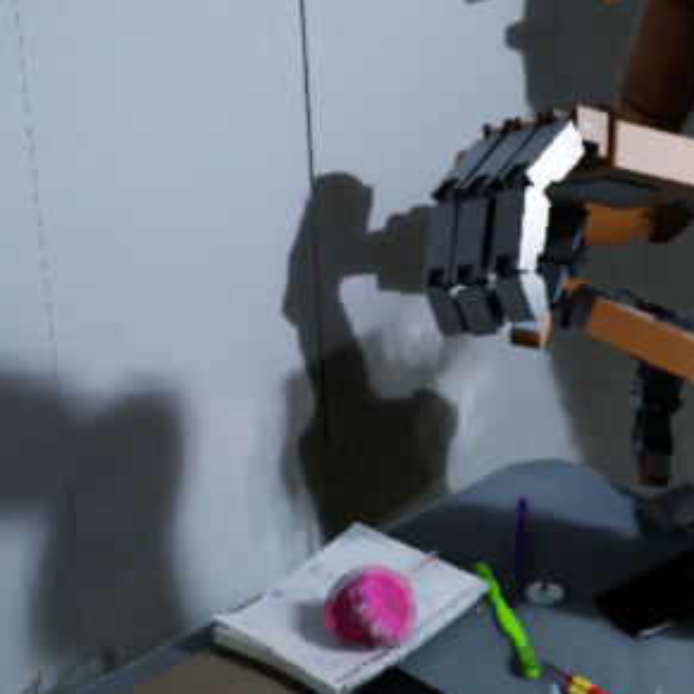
* **the spiral notebook at (268, 635) depth from viewpoint (meters):** 2.86
* **dist the spiral notebook at (268, 635) to the spot at pixel (456, 583) (meters):** 0.19
* **camera range to the spot at pixel (456, 583) (meters):** 2.94
* **the spot at pixel (561, 125) distance to camera (meters):** 2.36
* **depth to the spot at pixel (449, 304) (meters):** 2.38
* **the spot at pixel (435, 692) camera range (meters):** 2.83
* **the spot at pixel (552, 282) distance from lens (meters):** 2.51
